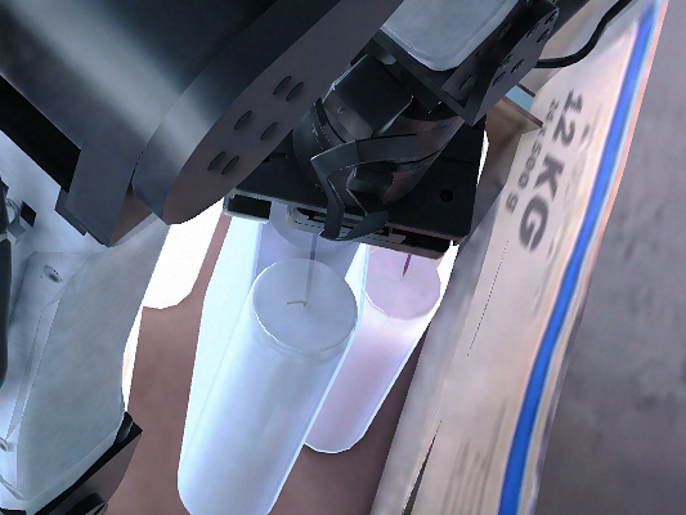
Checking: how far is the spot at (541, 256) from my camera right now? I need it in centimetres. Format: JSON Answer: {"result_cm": 123}
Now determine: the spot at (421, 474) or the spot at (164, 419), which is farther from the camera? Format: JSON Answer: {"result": "spot at (164, 419)"}
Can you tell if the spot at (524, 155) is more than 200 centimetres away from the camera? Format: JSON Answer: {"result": false}
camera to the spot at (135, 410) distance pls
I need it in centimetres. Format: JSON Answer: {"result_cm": 140}
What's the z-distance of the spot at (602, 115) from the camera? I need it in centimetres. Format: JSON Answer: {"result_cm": 127}
